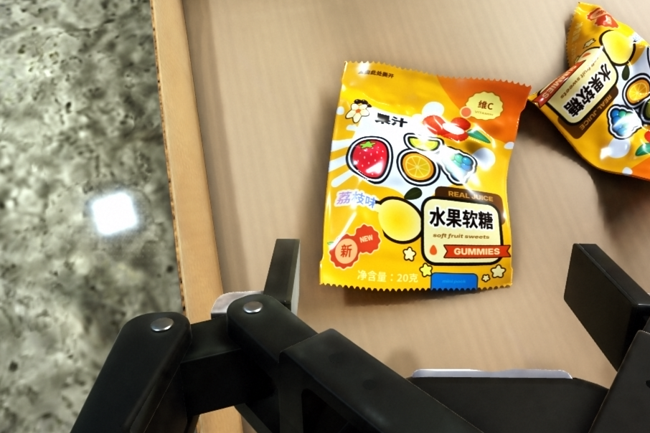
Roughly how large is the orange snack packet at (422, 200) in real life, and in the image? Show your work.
Real size ~ 10.5 cm
Endpoints: (413, 290), (435, 76)
Apparent size = sqrt((435 - 413)**2 + (290 - 76)**2) = 215 px
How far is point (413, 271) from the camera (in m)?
0.216
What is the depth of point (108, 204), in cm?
23.5
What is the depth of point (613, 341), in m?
0.134
